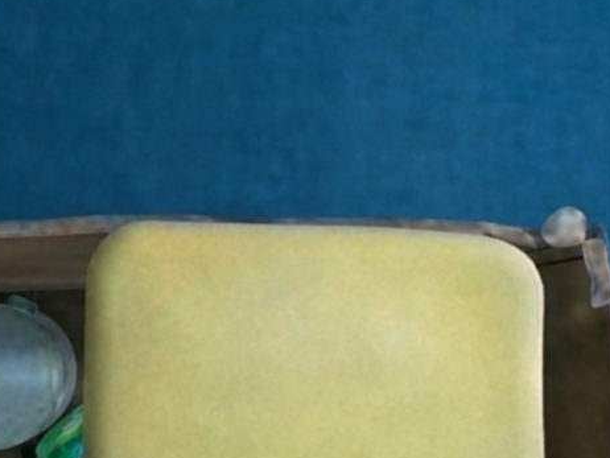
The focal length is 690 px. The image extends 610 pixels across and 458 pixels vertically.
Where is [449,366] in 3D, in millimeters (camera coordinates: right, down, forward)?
(22, 21, 107)

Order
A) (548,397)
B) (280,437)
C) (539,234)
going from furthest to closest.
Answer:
(548,397)
(539,234)
(280,437)

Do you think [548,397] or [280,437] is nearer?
[280,437]

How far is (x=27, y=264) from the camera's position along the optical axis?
189 mm

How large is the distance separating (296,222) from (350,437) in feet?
0.173

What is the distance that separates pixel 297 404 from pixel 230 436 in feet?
0.038

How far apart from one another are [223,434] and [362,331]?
2.7cm

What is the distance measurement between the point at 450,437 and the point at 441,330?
0.054ft

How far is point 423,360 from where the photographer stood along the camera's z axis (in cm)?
10.7

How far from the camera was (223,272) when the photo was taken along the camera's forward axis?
0.107 m

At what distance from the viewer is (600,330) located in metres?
0.153

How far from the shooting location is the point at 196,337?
106 mm

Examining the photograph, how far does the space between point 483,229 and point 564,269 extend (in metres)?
0.030

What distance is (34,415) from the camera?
0.258 meters

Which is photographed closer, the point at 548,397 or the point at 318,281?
the point at 318,281

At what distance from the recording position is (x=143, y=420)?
0.104 metres

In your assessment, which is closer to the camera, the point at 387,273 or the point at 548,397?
the point at 387,273

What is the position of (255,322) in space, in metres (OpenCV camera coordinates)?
(-0.008, 0.015, 0.107)

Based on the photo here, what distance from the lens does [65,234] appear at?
140 mm

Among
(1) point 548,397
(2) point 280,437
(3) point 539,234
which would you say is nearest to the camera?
(2) point 280,437

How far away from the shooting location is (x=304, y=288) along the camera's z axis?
0.353 feet

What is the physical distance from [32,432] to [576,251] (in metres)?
0.207

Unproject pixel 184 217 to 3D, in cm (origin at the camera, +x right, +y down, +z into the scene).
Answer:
(-2.5, -0.2, 14.1)
